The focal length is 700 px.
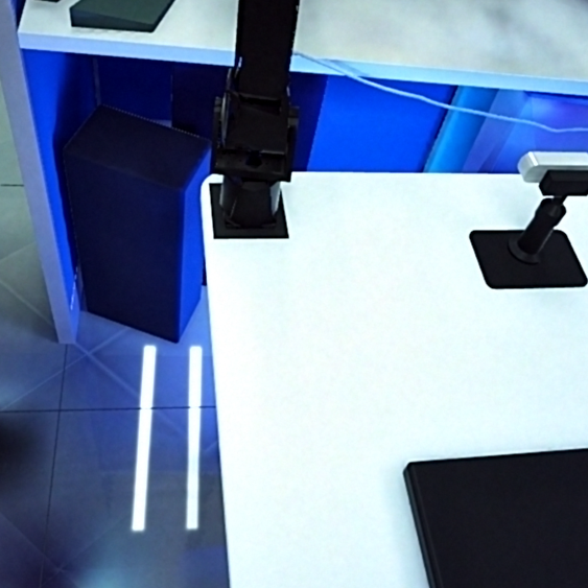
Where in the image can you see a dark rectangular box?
(147, 237)

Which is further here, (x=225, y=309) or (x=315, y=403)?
(x=225, y=309)

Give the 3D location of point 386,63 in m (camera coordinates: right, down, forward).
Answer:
(0.127, -0.315, 0.937)

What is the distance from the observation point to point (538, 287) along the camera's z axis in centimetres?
73.8

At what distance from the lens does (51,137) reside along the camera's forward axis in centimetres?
112.3

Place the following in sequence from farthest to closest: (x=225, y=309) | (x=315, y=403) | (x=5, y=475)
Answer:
(x=5, y=475), (x=225, y=309), (x=315, y=403)

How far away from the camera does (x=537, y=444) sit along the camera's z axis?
0.63 metres

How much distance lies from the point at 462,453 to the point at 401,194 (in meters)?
0.31

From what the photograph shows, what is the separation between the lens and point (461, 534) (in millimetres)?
551

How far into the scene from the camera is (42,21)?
0.88 meters

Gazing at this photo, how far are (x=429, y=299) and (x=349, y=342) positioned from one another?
0.10 m

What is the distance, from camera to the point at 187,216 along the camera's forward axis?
1.19 meters

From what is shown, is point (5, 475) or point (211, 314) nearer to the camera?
point (211, 314)

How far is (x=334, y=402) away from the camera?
626mm

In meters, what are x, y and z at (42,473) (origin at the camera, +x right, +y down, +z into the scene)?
(-0.466, 0.332, 1.298)

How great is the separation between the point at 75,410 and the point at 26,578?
1.021 ft

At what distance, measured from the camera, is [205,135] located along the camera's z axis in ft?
4.00

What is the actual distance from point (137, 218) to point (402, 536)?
797 millimetres
